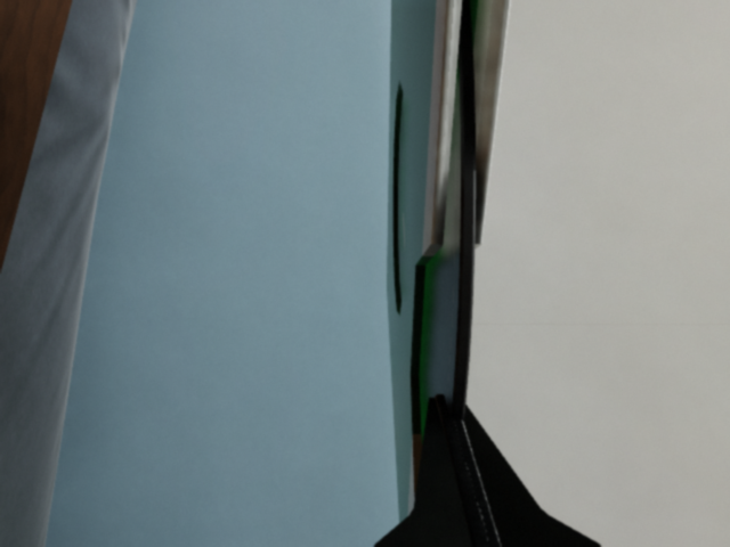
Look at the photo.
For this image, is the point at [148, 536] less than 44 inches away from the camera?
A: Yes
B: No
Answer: A
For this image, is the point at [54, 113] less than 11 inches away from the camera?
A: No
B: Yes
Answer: A
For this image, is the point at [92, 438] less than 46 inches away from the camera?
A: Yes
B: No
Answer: A
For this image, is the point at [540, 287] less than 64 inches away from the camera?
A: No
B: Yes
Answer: B
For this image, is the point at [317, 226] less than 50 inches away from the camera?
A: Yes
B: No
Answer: A
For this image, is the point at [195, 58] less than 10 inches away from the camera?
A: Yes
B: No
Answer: B
